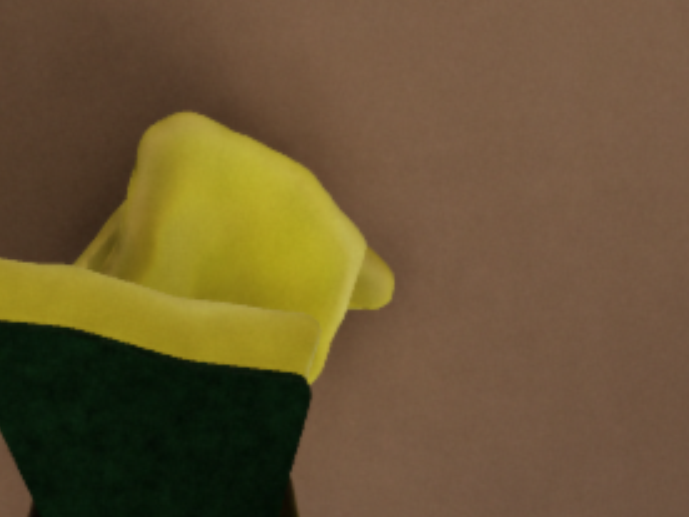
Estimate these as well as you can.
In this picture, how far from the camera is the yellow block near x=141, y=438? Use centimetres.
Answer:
16.3 cm
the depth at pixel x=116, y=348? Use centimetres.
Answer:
16.0 cm
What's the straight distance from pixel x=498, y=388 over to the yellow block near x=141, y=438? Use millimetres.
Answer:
133 mm
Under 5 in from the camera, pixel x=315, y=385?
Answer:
no
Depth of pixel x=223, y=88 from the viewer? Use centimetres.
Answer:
25.7 cm
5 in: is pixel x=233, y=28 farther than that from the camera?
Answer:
yes
